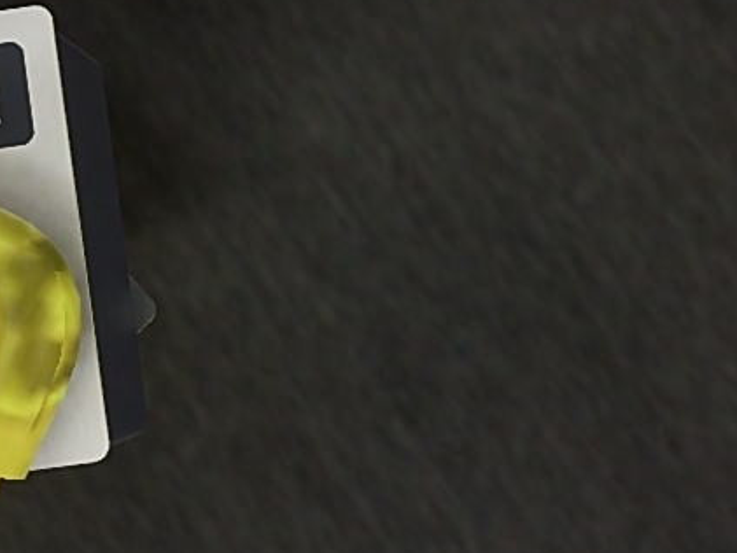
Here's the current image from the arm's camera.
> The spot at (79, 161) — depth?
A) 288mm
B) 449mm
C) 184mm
C
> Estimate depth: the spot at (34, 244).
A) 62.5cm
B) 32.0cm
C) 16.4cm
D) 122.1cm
C
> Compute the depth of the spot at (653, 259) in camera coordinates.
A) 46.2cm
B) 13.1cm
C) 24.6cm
C
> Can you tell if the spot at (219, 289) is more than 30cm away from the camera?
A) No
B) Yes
A
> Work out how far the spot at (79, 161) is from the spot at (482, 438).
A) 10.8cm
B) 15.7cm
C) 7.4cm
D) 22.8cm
A
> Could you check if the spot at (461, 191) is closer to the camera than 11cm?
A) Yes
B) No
B
